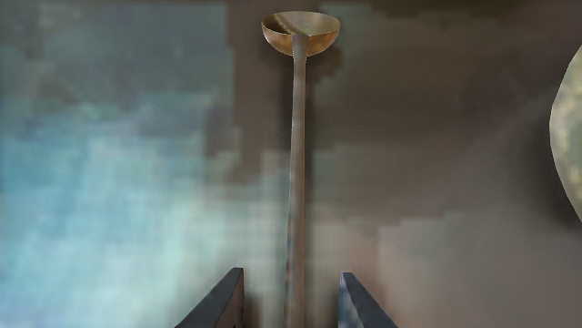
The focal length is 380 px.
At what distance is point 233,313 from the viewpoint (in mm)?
89

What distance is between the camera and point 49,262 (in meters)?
0.118

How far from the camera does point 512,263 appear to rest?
11.9cm

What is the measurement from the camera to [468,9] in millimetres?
205

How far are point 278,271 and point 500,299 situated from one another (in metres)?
0.067

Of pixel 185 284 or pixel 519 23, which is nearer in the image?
pixel 185 284

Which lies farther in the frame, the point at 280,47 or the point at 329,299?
the point at 280,47

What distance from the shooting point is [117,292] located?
0.369 feet

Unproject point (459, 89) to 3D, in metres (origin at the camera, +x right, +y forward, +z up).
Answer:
(0.075, 0.167, 0.033)

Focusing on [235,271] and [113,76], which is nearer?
[235,271]

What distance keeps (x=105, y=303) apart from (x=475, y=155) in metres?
0.137

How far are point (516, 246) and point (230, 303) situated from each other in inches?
3.73

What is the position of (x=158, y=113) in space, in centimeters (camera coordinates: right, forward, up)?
(-5.5, 15.7, 2.1)

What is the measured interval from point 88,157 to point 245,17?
10.7cm

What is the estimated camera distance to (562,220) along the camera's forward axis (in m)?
0.129

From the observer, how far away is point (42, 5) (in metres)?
0.204

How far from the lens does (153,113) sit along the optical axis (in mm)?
157
